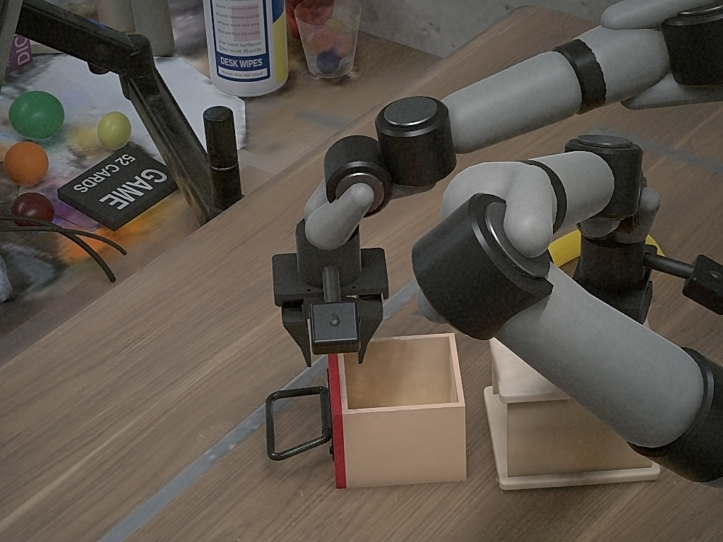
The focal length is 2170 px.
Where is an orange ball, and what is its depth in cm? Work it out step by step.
Position in the image: (32, 162)
Opposite edges: (3, 163), (48, 163)
Size in pixels = 48 - 3 = 45 px
True size: about 5.6 cm
Distance = focal length * true size / size in pixels = 2170 * 5.6 / 45 = 270.0 cm
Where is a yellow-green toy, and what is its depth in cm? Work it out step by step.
Position in the image: (107, 128)
Opposite edges: (114, 111), (114, 149)
Size in pixels = 149 - 111 = 38 px
True size: about 4.9 cm
Distance = focal length * true size / size in pixels = 2170 * 4.9 / 38 = 279.8 cm
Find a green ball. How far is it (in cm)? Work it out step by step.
Position in the image: (30, 108)
Opposite edges: (8, 115), (64, 115)
Size in pixels = 64 - 8 = 56 px
True size: about 7.2 cm
Distance = focal length * true size / size in pixels = 2170 * 7.2 / 56 = 279.0 cm
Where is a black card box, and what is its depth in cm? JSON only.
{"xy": [111, 193], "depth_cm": 267.9}
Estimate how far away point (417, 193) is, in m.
1.886
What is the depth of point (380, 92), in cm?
289.2
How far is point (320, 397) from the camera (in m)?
2.056
